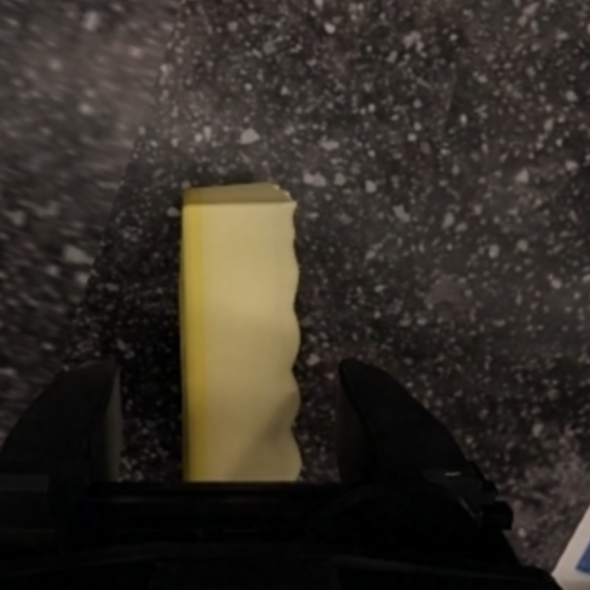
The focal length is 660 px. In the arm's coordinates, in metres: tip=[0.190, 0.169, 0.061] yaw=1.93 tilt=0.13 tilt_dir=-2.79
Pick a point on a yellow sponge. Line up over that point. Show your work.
Yellow sponge: pixel (217, 386)
Spot straight below the gripper: (226, 394)
Error right in the image ≈ -0.002 m
Error up in the image ≈ 0.002 m
Image right, in the arm's axes = (cos(yaw), sin(yaw)) = (cos(1.93), sin(1.93)) = (-0.352, 0.936)
Image up, in the arm's axes = (-sin(yaw), cos(yaw)) = (-0.936, -0.352)
Move = error right × image right + error up × image up = -0.002 × (-0.352, 0.936) + 0.002 × (-0.936, -0.352) = (-0.001, -0.003) m
Target = tip + move = (0.190, 0.169) + (-0.001, -0.003) = (0.189, 0.166) m
Distance to move = √((-0.001)² + (-0.003)²) = 0.003 m
Already lined up (within 0.02 m)? 0.003 < 0.02, so yes
